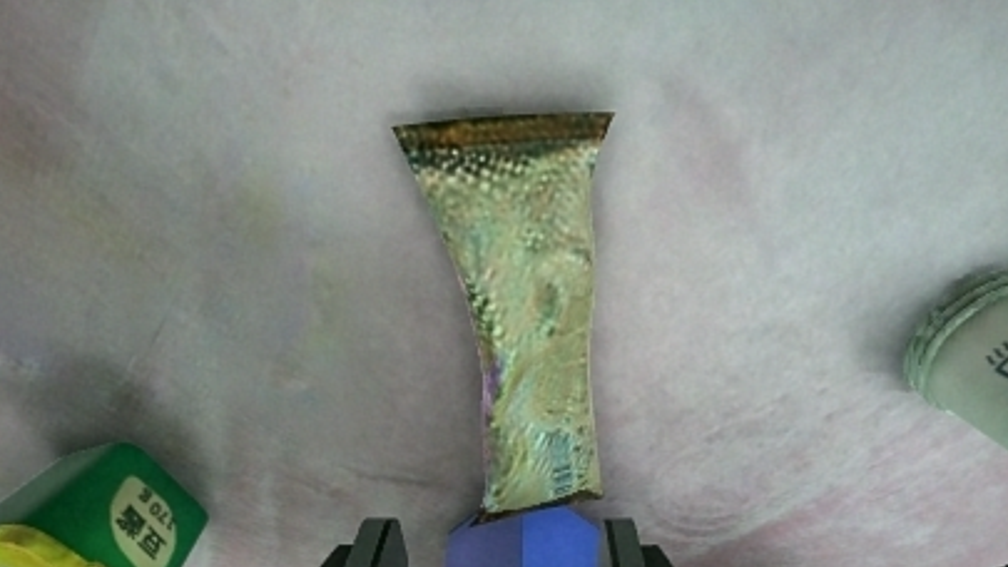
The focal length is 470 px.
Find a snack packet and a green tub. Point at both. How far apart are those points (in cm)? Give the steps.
Snack packet: at (538, 453), depth ~ 20.8 cm
Green tub: at (153, 533), depth ~ 25.0 cm
Gap in the image plane ~ 21.2 cm
Depth gap = 25.0 - 20.8 = 4.2 cm
Straight-line distance = sqrt(gap in the image plane**2 + depth gap**2) = sqrt(21.2**2 + 4.2**2) = 21.6 cm
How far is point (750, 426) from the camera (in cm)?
25.0
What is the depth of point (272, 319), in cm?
21.7
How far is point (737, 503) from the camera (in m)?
0.282
